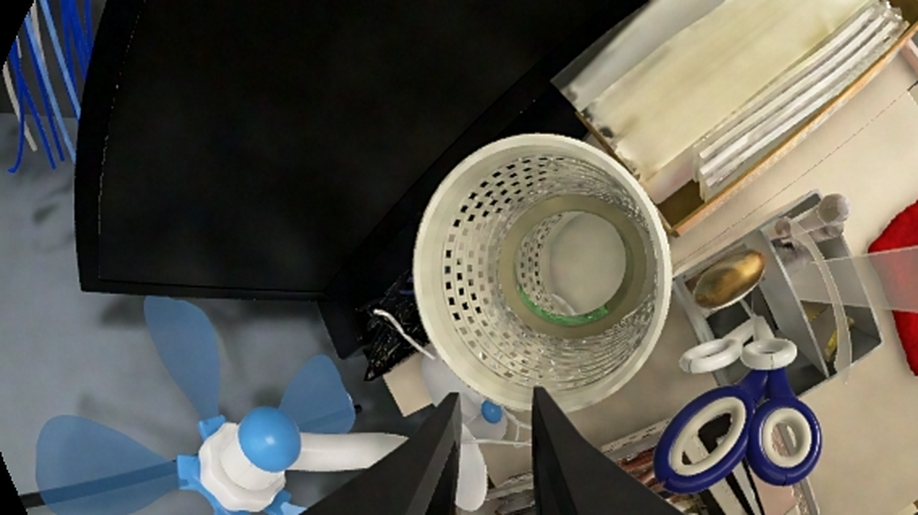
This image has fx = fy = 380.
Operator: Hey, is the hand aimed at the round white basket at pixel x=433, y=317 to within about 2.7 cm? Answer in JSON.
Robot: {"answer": false}
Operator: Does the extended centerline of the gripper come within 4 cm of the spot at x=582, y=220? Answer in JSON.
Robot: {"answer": false}
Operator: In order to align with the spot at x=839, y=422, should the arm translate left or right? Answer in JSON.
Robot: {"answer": "right"}
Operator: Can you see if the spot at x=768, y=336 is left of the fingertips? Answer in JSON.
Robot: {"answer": false}
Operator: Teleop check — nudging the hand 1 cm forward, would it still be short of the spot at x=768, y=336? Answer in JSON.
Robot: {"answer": true}
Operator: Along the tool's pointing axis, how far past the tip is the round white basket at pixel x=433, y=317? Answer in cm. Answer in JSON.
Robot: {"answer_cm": 9.6}
